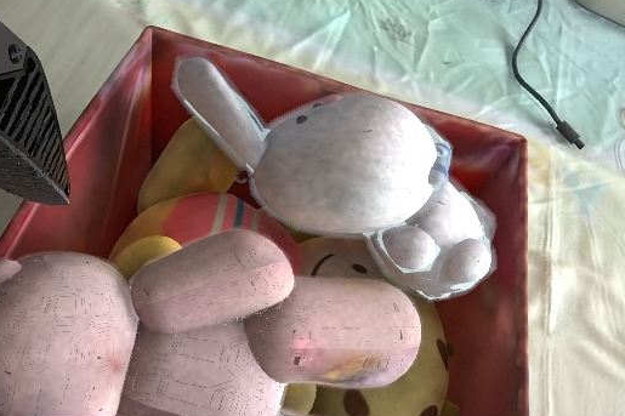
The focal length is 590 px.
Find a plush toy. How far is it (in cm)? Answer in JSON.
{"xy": [367, 189], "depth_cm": 21.1}
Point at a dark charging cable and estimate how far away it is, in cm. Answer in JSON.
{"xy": [572, 135], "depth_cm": 46.5}
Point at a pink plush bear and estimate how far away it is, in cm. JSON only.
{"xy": [151, 403], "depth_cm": 18.3}
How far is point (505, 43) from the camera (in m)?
0.523
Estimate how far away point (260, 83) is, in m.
0.283
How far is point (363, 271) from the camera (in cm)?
26.8
